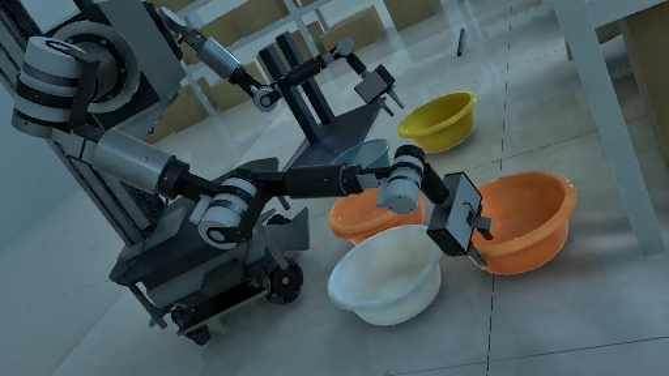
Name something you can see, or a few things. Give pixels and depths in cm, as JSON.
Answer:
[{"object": "yellow basin", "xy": [439, 119], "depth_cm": 211.3}, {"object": "white basin", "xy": [408, 256], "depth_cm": 142.1}]

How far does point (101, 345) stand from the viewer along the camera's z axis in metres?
1.98

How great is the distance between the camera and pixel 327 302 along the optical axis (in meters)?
1.50

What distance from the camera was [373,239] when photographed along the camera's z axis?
1432 millimetres

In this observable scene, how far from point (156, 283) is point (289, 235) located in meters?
0.41

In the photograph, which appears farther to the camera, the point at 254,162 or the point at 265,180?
the point at 254,162

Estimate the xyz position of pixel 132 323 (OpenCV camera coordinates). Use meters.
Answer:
(-0.728, 0.488, 2.009)

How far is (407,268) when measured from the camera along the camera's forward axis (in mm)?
1427

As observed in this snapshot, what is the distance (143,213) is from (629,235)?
1.20 m

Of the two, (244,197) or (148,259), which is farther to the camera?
(148,259)

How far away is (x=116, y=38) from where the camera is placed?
1232 mm

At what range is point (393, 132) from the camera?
2381 mm

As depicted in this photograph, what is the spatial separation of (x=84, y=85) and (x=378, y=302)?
0.71 m

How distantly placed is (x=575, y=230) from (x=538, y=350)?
0.35 metres

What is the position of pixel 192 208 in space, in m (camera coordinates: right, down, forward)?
(-0.431, 0.062, 1.693)

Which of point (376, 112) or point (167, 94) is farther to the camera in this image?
point (376, 112)

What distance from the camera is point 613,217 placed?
1.22m

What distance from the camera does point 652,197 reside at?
1216 millimetres
